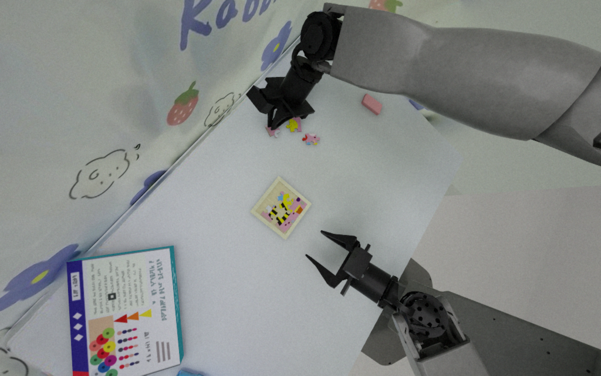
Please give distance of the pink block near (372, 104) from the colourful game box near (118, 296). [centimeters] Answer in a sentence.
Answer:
The vector from the pink block near (372, 104) to the colourful game box near (118, 296) has a length of 71.8 cm.
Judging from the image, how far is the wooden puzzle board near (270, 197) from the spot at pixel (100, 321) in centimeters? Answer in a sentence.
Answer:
A straight line from the wooden puzzle board near (270, 197) to the spot at pixel (100, 321) would be 37.6 cm long.
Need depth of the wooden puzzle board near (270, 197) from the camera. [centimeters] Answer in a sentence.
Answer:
Looking through the camera, the wooden puzzle board near (270, 197) is about 50.7 cm away.
